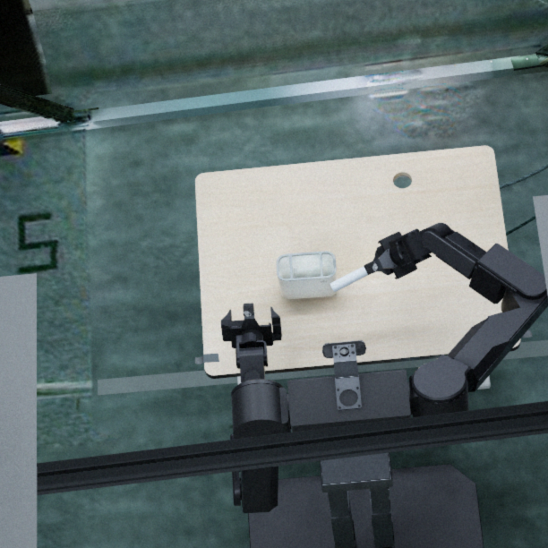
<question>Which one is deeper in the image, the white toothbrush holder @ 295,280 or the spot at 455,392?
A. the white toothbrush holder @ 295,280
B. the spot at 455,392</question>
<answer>A. the white toothbrush holder @ 295,280</answer>
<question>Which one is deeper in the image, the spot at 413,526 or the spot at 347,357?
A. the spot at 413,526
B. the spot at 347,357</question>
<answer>A. the spot at 413,526</answer>
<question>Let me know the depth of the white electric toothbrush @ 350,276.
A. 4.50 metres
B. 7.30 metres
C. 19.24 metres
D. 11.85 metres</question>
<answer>A. 4.50 metres</answer>
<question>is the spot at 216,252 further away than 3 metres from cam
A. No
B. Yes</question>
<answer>B. Yes</answer>
